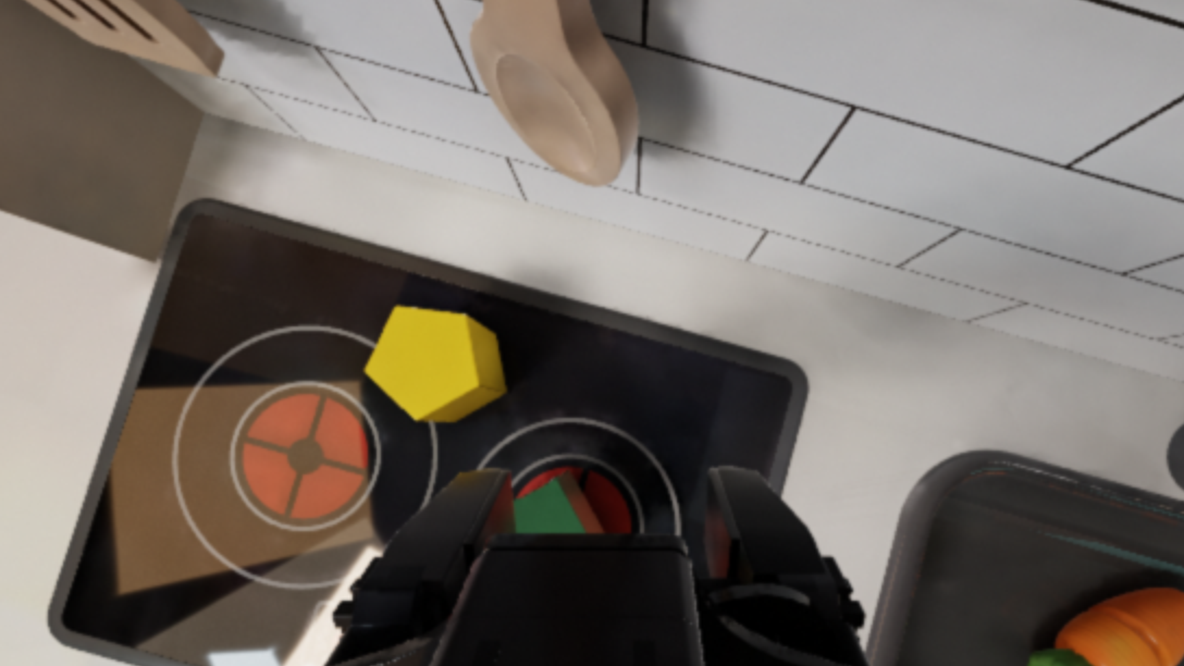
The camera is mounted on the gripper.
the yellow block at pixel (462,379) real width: 47 mm
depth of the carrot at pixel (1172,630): 250 mm
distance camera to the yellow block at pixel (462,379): 180 mm
